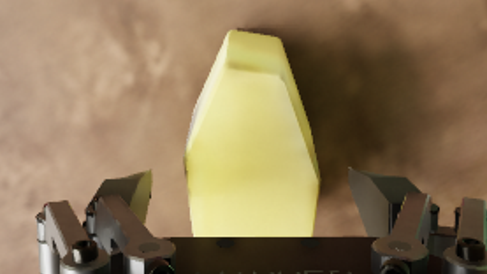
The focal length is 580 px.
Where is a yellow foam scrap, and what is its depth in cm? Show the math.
Pixel: (227, 187)
Edge pixels: (188, 133), (310, 133)
Apparent span = 310 - 188 = 122 px
Real span ~ 4.7 cm
Distance = focal length * real span / apparent span = 580 * 4.7 / 122 = 22.3 cm
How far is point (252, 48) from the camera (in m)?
0.23
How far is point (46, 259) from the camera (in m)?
0.16
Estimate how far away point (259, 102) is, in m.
0.21
